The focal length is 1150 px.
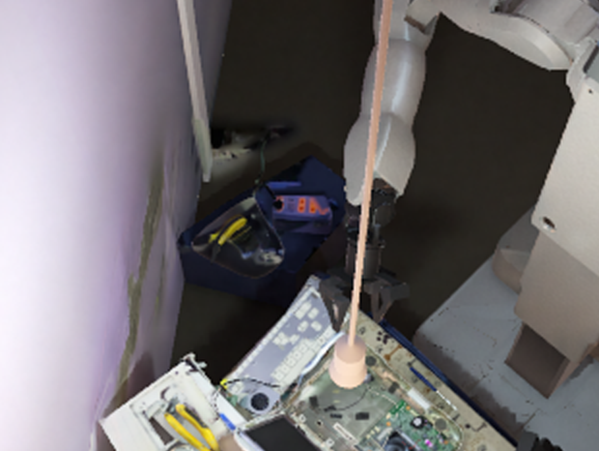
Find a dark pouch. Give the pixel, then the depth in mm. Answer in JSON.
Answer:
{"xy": [240, 252], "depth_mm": 2658}

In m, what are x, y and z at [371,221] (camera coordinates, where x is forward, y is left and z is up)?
(1.915, -0.120, 0.007)

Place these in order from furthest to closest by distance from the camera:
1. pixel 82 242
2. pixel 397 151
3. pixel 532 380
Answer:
pixel 532 380, pixel 397 151, pixel 82 242

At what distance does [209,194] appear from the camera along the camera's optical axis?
3.092m

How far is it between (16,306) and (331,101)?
186.8cm

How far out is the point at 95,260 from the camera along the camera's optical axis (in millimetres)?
1912

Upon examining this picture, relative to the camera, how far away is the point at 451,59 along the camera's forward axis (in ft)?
10.818

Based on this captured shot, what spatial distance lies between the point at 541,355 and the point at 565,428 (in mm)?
208

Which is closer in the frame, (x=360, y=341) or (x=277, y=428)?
(x=360, y=341)

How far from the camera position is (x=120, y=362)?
2.224 metres

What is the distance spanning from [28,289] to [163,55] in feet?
3.069

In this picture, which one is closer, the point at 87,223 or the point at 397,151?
the point at 87,223

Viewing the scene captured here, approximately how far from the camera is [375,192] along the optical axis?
1.924m

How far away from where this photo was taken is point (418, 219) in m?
3.059

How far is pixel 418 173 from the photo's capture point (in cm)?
312.4

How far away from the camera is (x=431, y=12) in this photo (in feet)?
6.826

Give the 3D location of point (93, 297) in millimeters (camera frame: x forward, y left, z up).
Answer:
(1926, 347, -121)

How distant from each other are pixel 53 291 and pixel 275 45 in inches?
70.86
